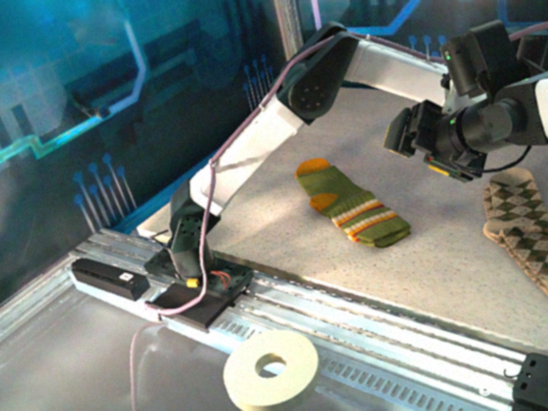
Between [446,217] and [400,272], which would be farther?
[446,217]

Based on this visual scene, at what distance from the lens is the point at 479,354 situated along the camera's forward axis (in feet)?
2.249

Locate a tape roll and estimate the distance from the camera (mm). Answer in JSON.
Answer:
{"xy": [296, 377], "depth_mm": 690}

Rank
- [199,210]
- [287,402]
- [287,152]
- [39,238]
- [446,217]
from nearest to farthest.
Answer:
[287,402] < [199,210] < [446,217] < [39,238] < [287,152]

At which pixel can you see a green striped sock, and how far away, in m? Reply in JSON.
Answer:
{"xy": [404, 234], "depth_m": 0.903}

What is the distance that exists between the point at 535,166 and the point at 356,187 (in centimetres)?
32.2

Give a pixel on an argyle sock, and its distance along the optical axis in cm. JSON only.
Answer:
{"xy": [515, 202], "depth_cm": 90.7}

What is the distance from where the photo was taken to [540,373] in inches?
24.48

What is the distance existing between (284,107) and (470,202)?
1.280 ft

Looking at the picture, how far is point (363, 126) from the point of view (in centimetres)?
129.1

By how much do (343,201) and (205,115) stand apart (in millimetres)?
469

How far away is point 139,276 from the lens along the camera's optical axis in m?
0.934

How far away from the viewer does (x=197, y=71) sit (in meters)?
1.286

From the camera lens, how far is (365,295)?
821 millimetres

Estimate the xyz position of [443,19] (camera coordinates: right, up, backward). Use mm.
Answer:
(388, 425, -1276)

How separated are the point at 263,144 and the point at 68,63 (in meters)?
0.457

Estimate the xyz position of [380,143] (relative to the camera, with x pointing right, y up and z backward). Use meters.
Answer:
(0.228, 0.134, -1.204)

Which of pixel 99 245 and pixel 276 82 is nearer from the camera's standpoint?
pixel 276 82

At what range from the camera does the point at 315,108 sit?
0.770m

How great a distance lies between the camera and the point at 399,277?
2.738 ft
